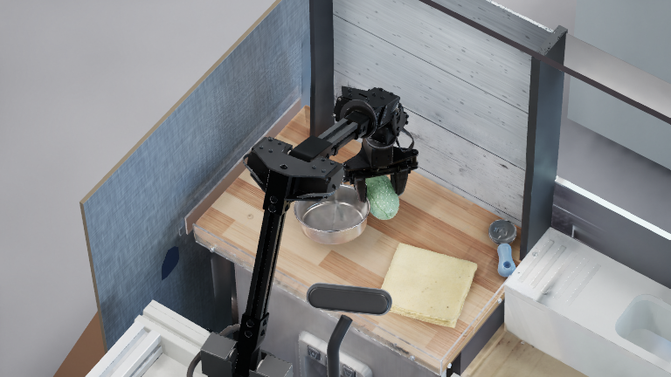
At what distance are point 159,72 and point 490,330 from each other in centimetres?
108.6

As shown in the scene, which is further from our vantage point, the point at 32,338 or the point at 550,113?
the point at 32,338

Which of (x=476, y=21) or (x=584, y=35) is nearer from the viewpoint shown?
(x=476, y=21)

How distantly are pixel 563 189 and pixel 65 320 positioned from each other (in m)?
0.97

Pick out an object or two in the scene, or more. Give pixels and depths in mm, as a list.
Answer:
- yellow folded cloth (437, 278): 3209 mm
- grey scoop (501, 230): 3255 mm

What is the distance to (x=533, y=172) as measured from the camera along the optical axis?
308.3 centimetres

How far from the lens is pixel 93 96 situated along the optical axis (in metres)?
4.10

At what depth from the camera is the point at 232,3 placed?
4.23 metres

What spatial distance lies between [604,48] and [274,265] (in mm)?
1074

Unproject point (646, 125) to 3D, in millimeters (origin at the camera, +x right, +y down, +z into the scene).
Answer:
(477, -97, 3890)

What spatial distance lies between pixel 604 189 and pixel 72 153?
843 mm

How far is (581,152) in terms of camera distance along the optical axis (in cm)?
401.0

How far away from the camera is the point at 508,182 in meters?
3.21

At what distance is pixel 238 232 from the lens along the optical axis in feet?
10.72

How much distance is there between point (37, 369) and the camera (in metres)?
3.77

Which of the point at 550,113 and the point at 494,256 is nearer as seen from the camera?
the point at 550,113

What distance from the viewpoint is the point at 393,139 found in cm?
315.6

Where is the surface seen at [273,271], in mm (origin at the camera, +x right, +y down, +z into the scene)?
(-71, 96, 2915)
